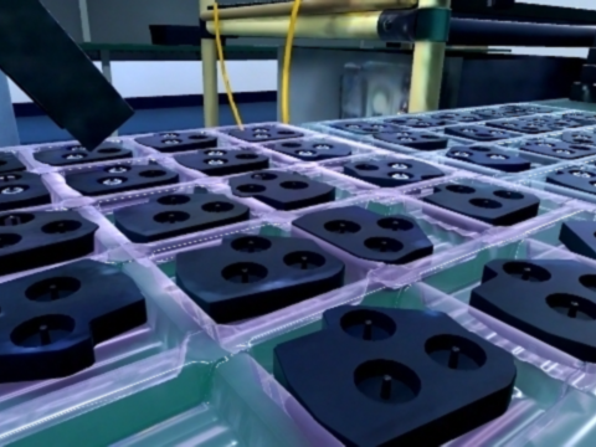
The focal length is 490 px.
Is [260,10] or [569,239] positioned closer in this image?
[569,239]

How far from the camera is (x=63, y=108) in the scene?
0.22m

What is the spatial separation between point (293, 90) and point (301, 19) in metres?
0.16

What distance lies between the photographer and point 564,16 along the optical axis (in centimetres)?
66.9

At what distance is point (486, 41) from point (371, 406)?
0.56 metres

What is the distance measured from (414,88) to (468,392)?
0.47 m

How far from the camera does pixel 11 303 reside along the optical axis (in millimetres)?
119

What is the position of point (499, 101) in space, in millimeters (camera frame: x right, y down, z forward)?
(267, -162, 646)

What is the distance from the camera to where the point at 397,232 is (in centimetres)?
16.9

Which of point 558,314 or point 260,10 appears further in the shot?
point 260,10

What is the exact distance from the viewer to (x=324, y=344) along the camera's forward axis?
107 mm

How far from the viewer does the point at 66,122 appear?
0.23m

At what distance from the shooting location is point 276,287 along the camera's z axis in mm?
130

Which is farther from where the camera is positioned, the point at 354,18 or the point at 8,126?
the point at 8,126

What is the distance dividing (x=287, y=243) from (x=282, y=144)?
15.5cm

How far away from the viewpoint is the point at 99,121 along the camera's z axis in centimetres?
23.5

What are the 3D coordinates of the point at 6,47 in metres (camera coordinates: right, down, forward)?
(-0.121, -0.073, 0.202)

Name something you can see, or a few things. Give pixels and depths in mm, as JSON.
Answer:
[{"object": "black housing", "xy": [427, 374], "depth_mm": 98}]
